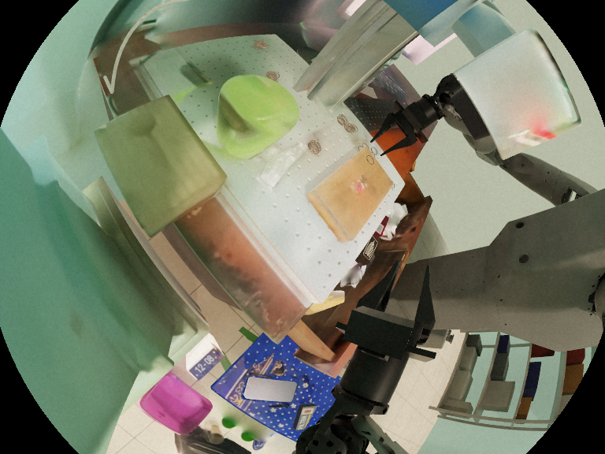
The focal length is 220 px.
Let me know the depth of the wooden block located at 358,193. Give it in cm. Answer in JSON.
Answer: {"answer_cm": 34.4}
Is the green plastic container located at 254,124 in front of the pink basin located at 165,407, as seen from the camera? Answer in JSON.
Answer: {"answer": true}
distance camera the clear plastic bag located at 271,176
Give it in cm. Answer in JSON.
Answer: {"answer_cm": 29.6}
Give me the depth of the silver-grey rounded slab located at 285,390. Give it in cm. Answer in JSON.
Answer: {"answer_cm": 52.9}
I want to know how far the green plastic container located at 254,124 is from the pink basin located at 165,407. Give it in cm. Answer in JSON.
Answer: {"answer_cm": 114.4}
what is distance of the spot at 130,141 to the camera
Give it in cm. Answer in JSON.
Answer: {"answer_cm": 19.1}
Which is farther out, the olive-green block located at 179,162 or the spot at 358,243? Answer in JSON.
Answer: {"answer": "spot at 358,243"}
